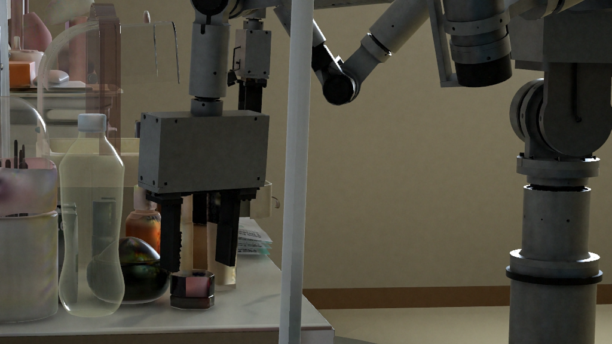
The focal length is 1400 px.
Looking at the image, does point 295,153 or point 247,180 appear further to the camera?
point 247,180

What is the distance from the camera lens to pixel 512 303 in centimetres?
212.6

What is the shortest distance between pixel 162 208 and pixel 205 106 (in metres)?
0.125

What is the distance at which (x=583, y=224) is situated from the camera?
2090 mm

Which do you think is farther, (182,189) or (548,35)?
(548,35)

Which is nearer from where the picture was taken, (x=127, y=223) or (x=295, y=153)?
(x=295, y=153)

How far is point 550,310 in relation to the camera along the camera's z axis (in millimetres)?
2076

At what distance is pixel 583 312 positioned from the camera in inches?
82.10

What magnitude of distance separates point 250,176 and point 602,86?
2.255 ft

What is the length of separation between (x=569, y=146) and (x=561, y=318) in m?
0.258

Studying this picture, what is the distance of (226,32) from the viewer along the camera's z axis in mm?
1528

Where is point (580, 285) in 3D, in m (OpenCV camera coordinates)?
(0.405, 0.168, 2.068)

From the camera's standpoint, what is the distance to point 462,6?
144.5 centimetres

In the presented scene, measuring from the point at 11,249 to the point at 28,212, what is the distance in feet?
0.141

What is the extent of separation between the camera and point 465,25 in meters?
1.449

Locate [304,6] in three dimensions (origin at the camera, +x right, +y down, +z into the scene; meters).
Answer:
(-0.001, -0.121, 1.024)

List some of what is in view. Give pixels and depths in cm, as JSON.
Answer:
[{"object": "clear bottle", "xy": [86, 292], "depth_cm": 150.2}, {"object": "small dark jar", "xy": [191, 282], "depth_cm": 156.8}]

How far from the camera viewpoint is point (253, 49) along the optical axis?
94.20 inches
